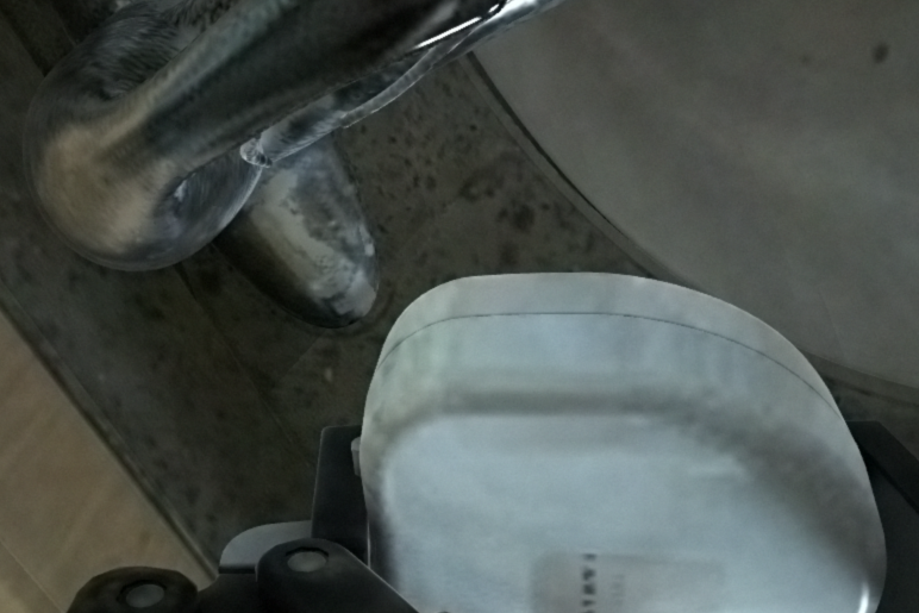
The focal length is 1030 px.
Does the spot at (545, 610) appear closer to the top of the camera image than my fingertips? No.
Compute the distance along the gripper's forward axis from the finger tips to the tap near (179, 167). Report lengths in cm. 3.0 cm.
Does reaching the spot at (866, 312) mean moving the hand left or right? Right.
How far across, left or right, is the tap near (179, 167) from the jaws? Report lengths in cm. Left by 7.0 cm.
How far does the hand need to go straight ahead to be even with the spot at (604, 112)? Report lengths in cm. 21.9 cm.
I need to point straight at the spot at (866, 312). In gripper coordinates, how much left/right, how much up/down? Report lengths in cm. Right by 12.8 cm and down by 3.4 cm.
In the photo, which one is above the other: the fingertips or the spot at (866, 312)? The spot at (866, 312).
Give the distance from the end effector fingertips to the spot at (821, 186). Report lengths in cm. 26.4 cm.
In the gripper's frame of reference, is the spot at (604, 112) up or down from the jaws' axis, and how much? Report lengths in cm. Up by 2.3 cm.
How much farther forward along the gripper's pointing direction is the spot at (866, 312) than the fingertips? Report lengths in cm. 17.6 cm.
